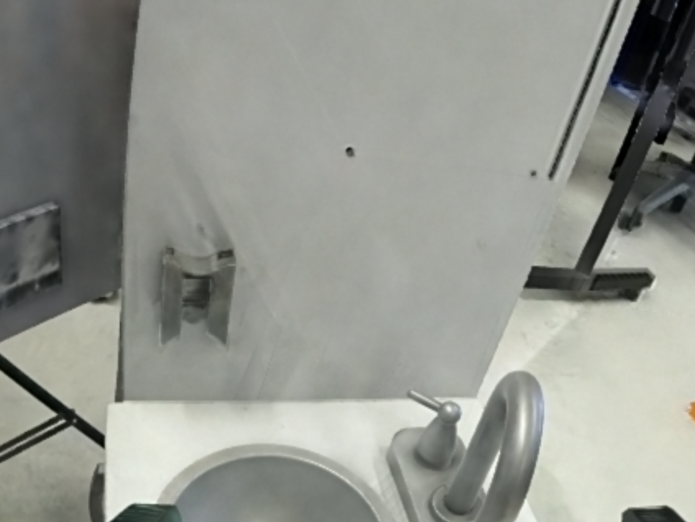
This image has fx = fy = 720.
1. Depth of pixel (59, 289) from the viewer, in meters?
Roughly 0.678 m.
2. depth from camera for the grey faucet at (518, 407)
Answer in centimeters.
Roughly 34.4 cm.
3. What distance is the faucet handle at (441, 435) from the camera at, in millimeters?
That's 481 mm.
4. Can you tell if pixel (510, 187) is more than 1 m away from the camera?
no
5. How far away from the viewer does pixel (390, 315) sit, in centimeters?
I'd estimate 51.9 cm.
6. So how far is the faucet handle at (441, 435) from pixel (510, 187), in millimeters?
About 176 mm apart.
